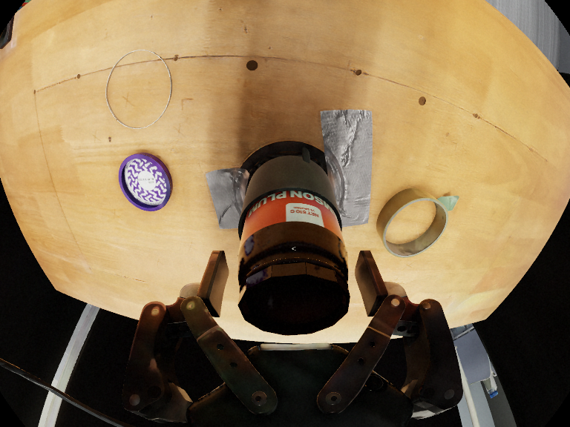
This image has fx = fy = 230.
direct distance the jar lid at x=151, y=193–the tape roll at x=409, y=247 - 30.8 cm
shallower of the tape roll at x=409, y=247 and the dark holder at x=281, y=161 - the dark holder
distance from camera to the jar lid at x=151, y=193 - 22.5 cm
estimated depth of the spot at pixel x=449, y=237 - 26.7 cm
